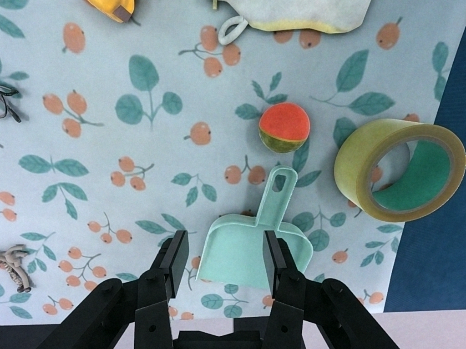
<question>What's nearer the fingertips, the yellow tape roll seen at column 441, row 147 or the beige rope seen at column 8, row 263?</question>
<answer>yellow tape roll</answer>
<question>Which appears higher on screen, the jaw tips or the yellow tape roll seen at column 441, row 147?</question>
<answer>the yellow tape roll seen at column 441, row 147</answer>
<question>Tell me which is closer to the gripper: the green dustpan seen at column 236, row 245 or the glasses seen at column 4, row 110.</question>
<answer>green dustpan</answer>
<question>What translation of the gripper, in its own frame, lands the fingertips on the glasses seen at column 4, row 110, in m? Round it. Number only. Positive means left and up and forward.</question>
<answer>+0.23, +0.09, +0.10</answer>
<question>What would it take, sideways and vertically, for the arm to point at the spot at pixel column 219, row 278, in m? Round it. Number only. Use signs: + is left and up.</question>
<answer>+0.01, -0.15</answer>
